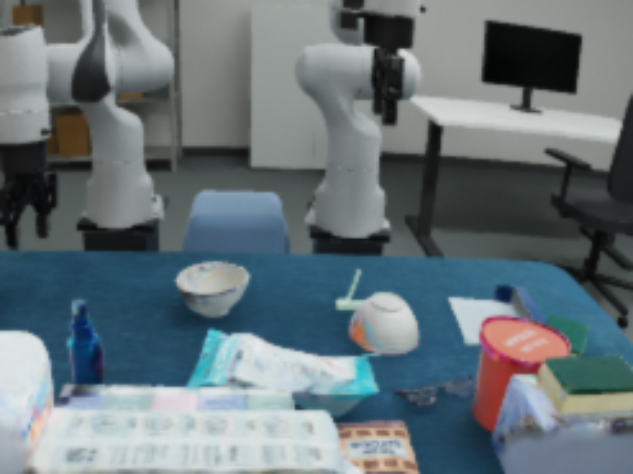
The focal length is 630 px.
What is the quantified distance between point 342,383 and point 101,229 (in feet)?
2.494

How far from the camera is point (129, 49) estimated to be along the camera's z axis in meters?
1.200

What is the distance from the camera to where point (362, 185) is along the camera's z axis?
130.0cm

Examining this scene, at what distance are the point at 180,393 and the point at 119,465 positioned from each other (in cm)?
16.8

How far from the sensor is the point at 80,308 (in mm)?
679

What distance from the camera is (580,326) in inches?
38.60

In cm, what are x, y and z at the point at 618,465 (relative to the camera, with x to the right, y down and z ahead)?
(36.1, 24.9, 65.0)

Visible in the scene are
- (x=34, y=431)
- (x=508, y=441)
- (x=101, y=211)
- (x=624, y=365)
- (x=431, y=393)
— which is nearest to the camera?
(x=34, y=431)

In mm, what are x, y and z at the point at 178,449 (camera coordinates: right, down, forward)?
(-129, 203, 572)

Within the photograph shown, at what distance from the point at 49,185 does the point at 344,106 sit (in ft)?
1.919

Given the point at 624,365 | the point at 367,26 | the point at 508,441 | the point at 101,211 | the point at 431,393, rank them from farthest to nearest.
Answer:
1. the point at 101,211
2. the point at 367,26
3. the point at 431,393
4. the point at 624,365
5. the point at 508,441

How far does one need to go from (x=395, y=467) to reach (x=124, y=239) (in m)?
0.854

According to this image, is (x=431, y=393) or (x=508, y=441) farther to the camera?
(x=431, y=393)

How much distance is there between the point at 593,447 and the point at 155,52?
3.467ft

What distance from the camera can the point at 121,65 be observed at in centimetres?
119.2

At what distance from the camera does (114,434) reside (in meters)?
0.586

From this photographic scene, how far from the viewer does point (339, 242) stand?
1324 mm

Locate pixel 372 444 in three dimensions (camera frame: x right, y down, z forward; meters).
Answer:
(0.068, 0.230, 0.685)

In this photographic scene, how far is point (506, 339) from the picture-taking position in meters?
0.748

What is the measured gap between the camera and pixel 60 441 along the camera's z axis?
1.858ft

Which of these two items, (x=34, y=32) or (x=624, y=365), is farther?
(x=34, y=32)

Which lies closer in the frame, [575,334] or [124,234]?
[575,334]

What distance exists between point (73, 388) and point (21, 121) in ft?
1.333
